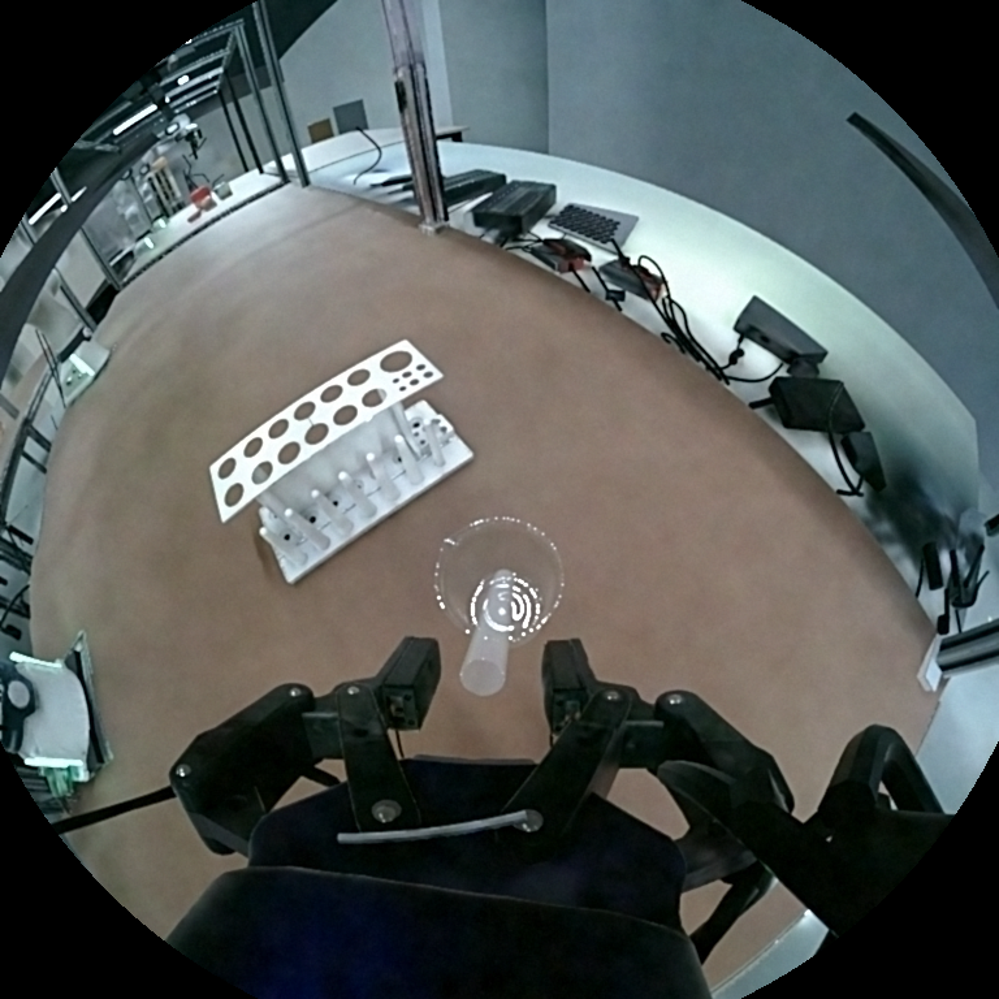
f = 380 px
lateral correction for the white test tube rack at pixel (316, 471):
left
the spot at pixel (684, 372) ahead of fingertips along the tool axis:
27.1 cm
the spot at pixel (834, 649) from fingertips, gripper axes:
right 33.8 cm, down 8.3 cm and forward 10.9 cm
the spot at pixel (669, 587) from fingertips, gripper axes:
right 14.8 cm, down 1.0 cm and forward 15.3 cm
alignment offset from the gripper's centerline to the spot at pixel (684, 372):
right 22.4 cm and up 22.4 cm
